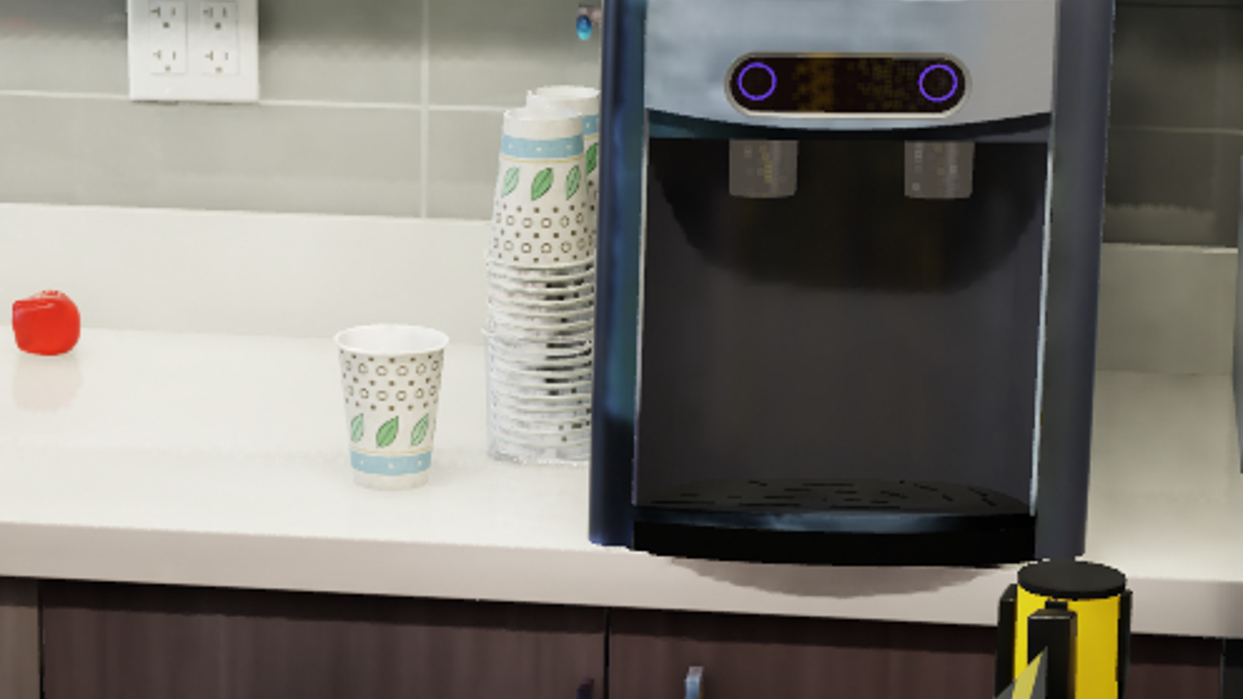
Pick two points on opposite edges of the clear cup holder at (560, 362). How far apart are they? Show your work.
Physical span ≈ 10.3 cm
Edges: (536, 336), (536, 462)
Apparent span = 462 - 336 = 126 px
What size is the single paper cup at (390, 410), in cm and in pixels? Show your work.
Physical span ≈ 13.4 cm
Edges: (390, 326), (390, 491)
Apparent span = 491 - 326 = 165 px
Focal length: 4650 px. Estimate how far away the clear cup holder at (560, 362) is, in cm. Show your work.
Distance from the camera = focal length × physical span / apparent span = 4650 × 10.3 / 126 = 380.1 cm
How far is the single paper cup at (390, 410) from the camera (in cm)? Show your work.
Distance from the camera = focal length × physical span / apparent span = 4650 × 13.4 / 165 = 377.6 cm
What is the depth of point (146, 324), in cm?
408.2
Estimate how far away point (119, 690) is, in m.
3.544
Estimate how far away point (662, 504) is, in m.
3.425
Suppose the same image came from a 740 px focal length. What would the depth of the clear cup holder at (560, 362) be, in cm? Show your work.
Distance from the camera = focal length × physical span / apparent span = 740 × 10.3 / 126 = 60.5 cm
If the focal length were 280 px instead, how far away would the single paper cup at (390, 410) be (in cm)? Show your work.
Distance from the camera = focal length × physical span / apparent span = 280 × 13.4 / 165 = 22.7 cm
